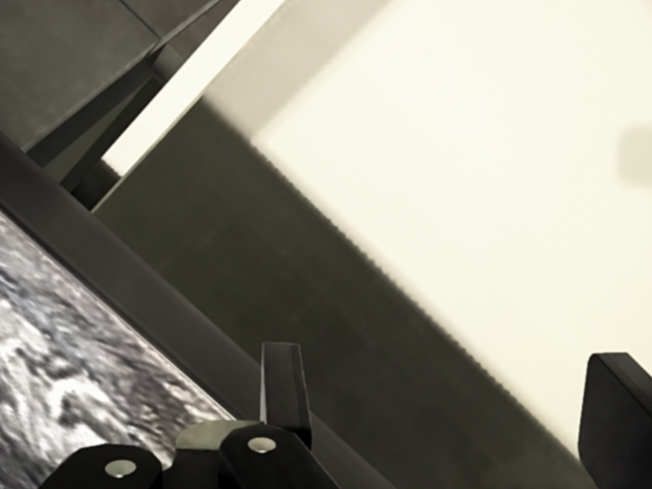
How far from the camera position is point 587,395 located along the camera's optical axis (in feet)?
0.554

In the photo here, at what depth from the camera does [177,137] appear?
0.505 metres

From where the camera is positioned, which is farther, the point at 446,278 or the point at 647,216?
the point at 446,278

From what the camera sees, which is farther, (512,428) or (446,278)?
(512,428)

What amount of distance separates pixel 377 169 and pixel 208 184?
99 mm

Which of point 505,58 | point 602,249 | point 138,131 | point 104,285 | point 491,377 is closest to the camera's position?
point 104,285

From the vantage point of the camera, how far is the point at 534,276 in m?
0.500

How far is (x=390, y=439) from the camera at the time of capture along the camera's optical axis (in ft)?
1.889

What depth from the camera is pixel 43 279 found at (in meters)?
0.335

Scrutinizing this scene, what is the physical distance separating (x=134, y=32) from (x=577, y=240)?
26.4 centimetres

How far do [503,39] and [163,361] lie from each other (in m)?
0.230

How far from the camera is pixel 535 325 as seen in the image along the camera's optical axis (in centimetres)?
51.4

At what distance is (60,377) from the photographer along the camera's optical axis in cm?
35.7

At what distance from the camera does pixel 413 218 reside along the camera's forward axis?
1.635ft

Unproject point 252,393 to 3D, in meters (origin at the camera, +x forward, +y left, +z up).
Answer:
(0.363, 0.030, -0.060)

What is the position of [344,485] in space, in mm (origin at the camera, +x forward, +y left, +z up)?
(369, -8, -100)

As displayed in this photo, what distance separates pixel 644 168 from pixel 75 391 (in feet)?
0.971

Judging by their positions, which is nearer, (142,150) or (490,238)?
(142,150)

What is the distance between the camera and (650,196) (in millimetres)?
465

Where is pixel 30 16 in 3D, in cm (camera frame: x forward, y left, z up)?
(42.8, 14.2, 10.9)

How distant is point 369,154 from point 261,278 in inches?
4.18

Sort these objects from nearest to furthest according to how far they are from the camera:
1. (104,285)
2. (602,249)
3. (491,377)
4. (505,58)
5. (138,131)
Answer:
(104,285) < (138,131) < (505,58) < (602,249) < (491,377)

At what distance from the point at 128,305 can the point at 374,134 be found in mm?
189
